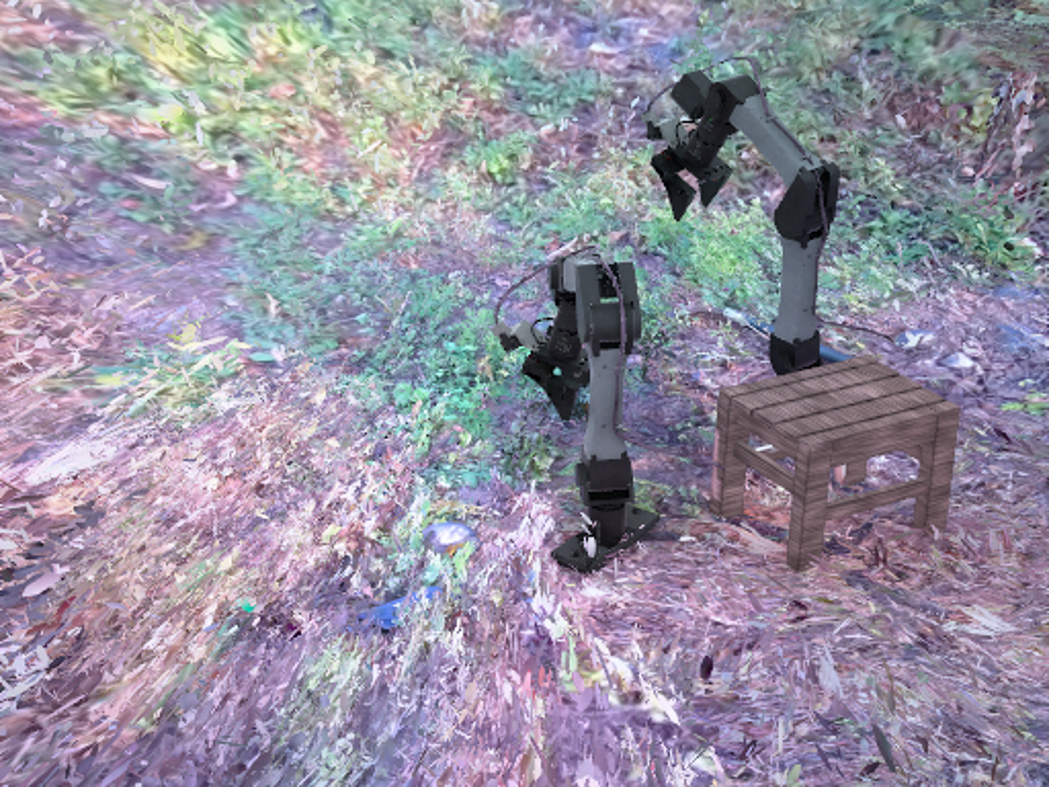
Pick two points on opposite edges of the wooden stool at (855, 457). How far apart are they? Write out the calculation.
Actual span ≈ 41.0 cm
Endpoints: (711, 491), (956, 434)
Span in pixels = sqrt((956 - 711)^2 + (491 - 434)^2) = 252 px
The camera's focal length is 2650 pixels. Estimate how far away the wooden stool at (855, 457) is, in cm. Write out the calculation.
Distance from the camera = focal length * actual span / span in pixels = 2650 * 41.0 / 252 = 431.2 cm
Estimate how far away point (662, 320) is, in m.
4.835
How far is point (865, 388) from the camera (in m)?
4.332
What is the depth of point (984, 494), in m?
4.488
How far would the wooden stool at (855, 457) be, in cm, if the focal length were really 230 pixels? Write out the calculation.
Distance from the camera = focal length * actual span / span in pixels = 230 * 41.0 / 252 = 37.4 cm
